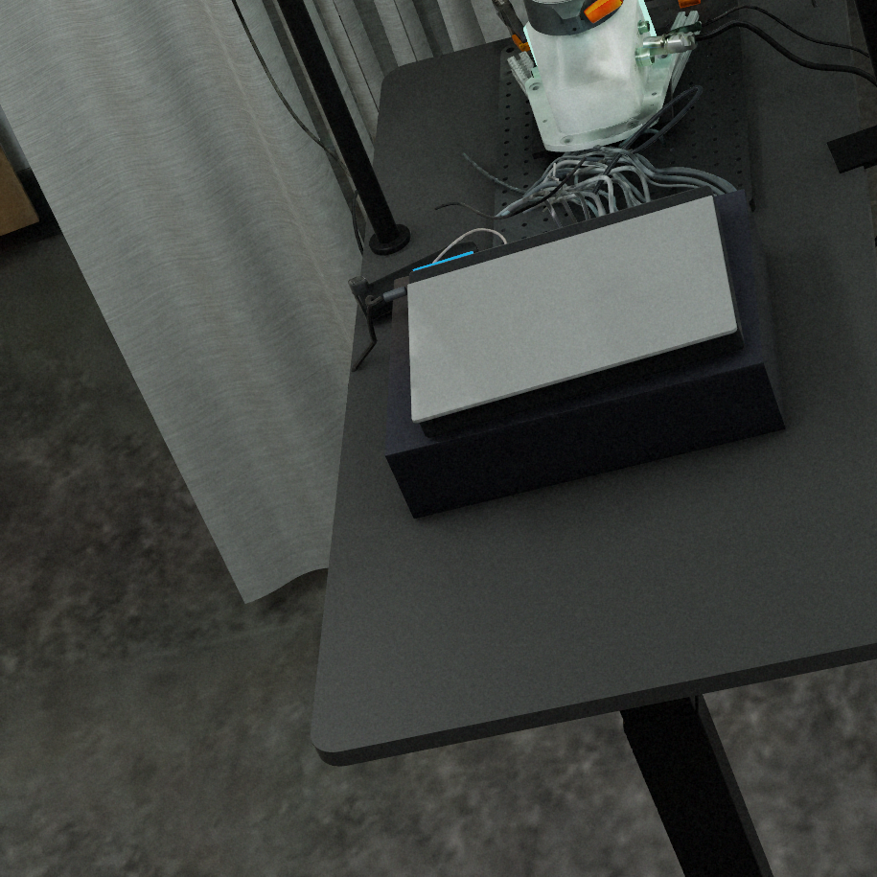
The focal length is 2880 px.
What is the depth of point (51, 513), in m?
4.814
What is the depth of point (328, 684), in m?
2.852
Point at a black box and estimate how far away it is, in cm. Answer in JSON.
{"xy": [744, 385], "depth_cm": 288.7}
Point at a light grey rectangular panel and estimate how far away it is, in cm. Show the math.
Position in the image: (663, 270)
Opposite edges: (410, 356), (729, 265)
Apparent size = sqrt((729 - 410)**2 + (356 - 265)**2) = 332 px
True size ~ 34.3 cm
Distance from the camera = focal length * true size / apparent size = 2880 * 34.3 / 332 = 297.5 cm
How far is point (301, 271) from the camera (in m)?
4.117
